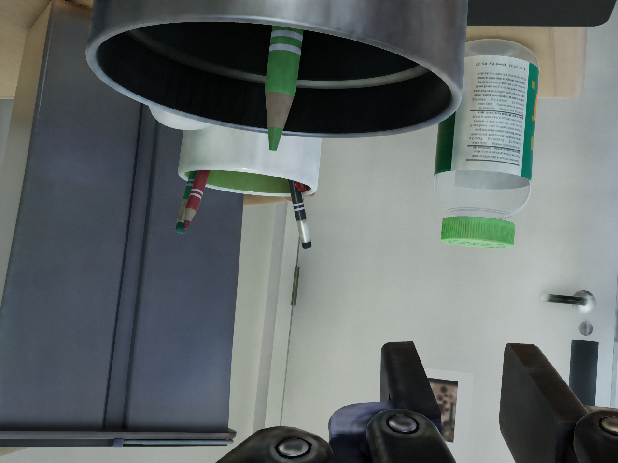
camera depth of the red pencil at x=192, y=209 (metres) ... 0.417
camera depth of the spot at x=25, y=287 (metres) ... 0.585
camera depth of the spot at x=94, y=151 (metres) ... 0.622
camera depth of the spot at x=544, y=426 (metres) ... 0.137
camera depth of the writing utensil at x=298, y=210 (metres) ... 0.475
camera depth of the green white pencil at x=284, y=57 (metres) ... 0.160
